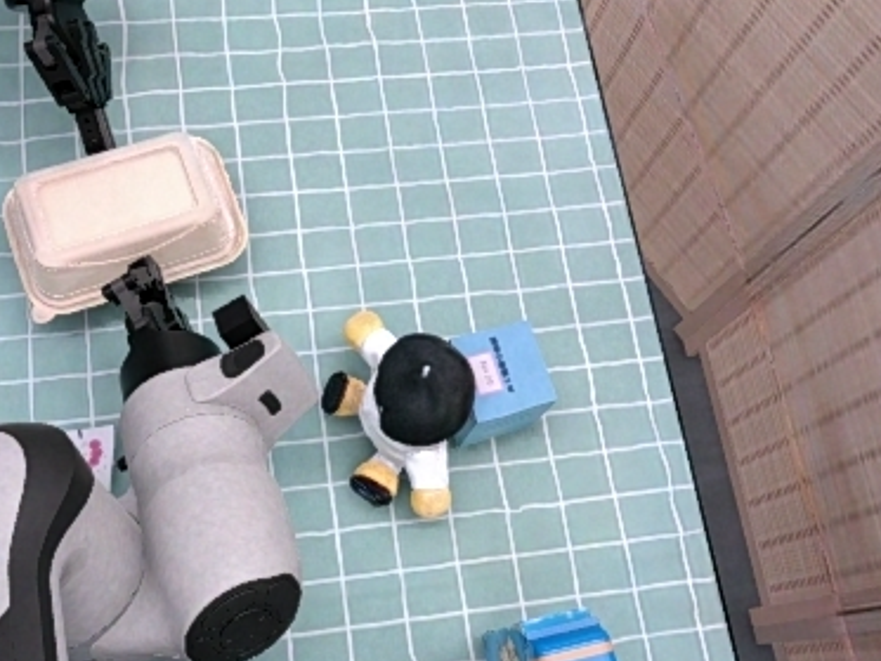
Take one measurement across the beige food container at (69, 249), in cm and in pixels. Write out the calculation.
True size ~ 17.2 cm
Opposite edges: (19, 248), (224, 185)
Size in the image = sqrt((224 - 19)**2 + (248 - 185)**2) = 214 px
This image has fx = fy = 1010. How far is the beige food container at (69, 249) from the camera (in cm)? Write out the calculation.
Depth = focal length * true size / size in the image = 1010 * 17.2 / 214 = 81.2 cm
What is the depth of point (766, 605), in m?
1.557
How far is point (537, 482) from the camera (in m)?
0.859
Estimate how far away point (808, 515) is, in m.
1.415
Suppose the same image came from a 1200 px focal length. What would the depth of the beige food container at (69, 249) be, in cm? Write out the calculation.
Depth = focal length * true size / size in the image = 1200 * 17.2 / 214 = 96.4 cm
